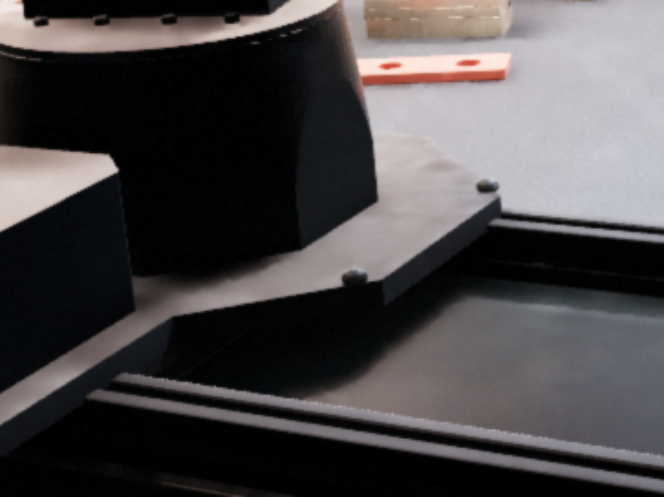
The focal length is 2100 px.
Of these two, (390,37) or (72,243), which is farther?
(390,37)

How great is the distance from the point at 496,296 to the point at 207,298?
0.11 meters

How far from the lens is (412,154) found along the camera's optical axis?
77.6cm

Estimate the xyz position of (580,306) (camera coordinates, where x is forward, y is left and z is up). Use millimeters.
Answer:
(690, -82, -19)

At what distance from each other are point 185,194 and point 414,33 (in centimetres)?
39.2

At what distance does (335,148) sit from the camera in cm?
69.8

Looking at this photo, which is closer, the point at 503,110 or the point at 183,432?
the point at 183,432

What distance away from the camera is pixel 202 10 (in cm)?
69.2

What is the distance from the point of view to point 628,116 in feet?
2.90

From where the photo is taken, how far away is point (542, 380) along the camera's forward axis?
635mm

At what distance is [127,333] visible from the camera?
2.062 ft

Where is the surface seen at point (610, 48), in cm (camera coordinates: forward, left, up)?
(99.2, -13.2, 9.5)

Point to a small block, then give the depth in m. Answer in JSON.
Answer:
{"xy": [496, 22], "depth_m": 1.027}

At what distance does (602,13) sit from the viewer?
1058 mm

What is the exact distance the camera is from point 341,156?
0.70m

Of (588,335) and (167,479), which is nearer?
(167,479)

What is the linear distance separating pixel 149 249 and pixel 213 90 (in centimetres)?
5.5

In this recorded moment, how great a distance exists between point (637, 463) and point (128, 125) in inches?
8.39
